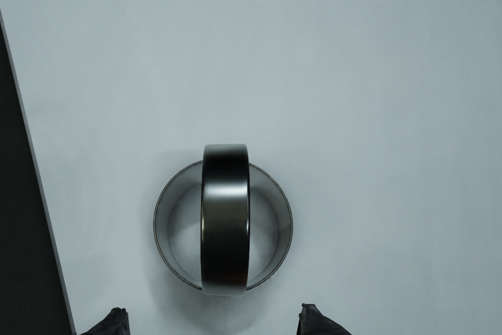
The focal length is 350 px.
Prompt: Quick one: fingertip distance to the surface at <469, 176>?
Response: That's about 0.16 m.

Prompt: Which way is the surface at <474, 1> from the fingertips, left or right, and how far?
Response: I'd say 0.15 m right.

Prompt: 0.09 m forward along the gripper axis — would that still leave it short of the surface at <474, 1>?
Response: Yes.

